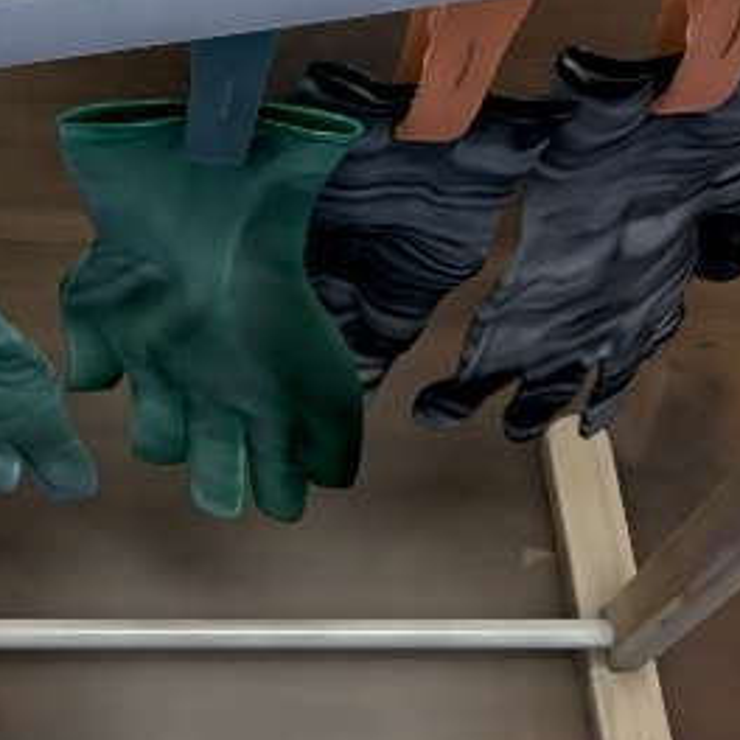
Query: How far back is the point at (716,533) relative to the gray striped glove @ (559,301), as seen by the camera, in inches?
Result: About 3.1 inches.
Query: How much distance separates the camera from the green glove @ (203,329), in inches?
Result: About 12.9 inches.
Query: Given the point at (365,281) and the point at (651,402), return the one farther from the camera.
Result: The point at (651,402).
